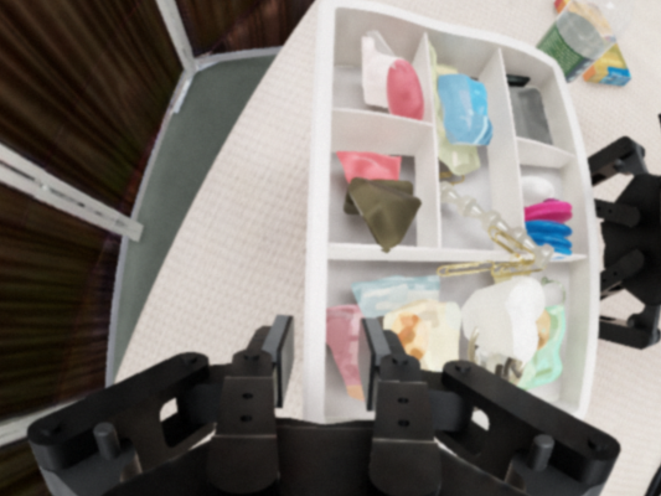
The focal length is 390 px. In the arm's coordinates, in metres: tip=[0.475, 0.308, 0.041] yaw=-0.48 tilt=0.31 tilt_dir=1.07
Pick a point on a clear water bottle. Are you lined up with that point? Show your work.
Clear water bottle: pixel (589, 8)
Going straight down, the gripper lands at: (326, 338)
Offset right in the image ≈ 0.230 m
Offset up in the image ≈ 0.269 m
Image right, in the arm's axes = (cos(yaw), sin(yaw)) = (cos(-0.48), sin(-0.48)) = (0.887, -0.462)
Image up, in the arm's axes = (-sin(yaw), cos(yaw)) = (0.462, 0.887)
Move = offset right × image right + offset up × image up = 0.230 × (0.887, -0.462) + 0.269 × (0.462, 0.887) = (0.328, 0.132) m
New position = tip + move = (0.475, 0.308) + (0.328, 0.132) = (0.803, 0.440) m
Length of the move = √(0.328² + 0.132²) = 0.354 m
Lined up (within 0.02 m)? 0.354 ≥ 0.02, so no
